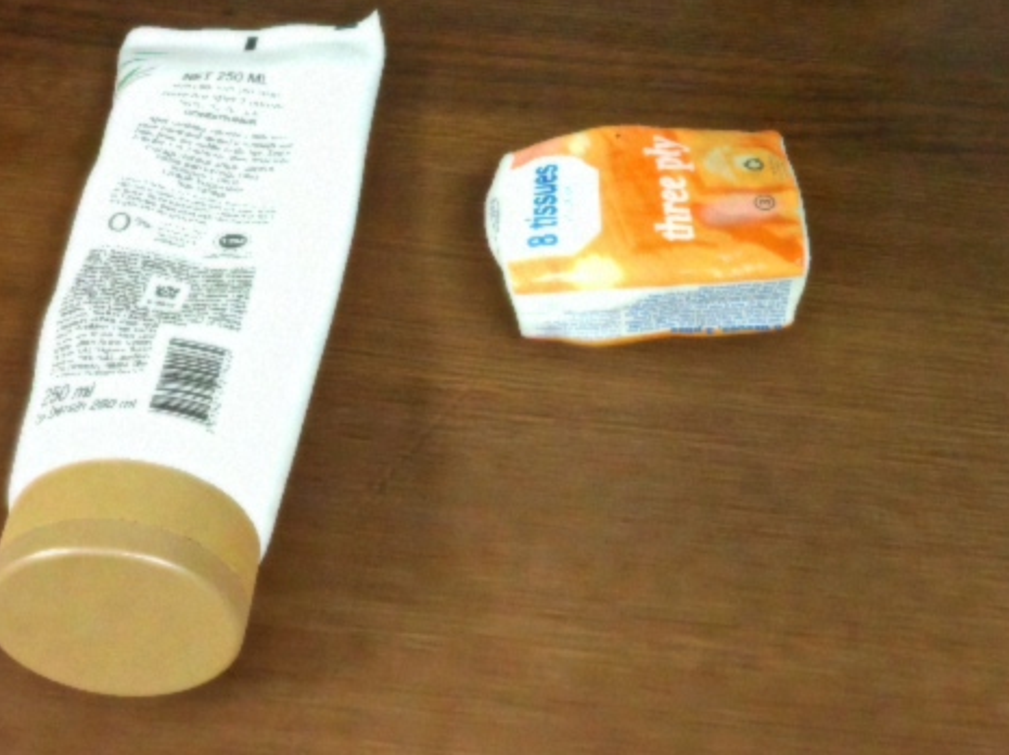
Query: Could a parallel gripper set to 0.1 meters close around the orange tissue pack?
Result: Yep.
